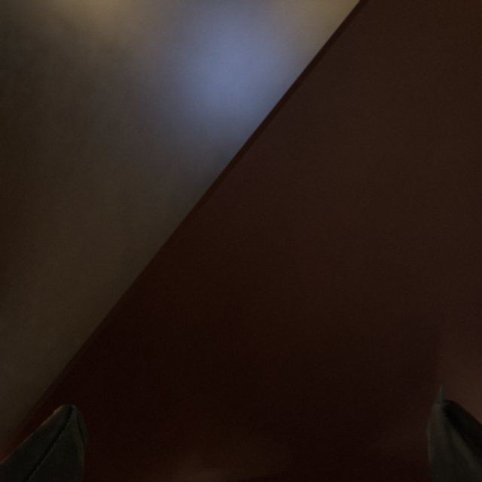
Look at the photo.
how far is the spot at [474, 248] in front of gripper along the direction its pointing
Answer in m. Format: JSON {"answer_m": 0.084}
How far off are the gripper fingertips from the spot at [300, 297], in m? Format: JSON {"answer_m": 0.087}
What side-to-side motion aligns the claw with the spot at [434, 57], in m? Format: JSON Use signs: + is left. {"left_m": -0.069}
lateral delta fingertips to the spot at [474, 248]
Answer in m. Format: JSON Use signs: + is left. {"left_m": -0.083}
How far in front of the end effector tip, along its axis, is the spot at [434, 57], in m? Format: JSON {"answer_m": 0.126}
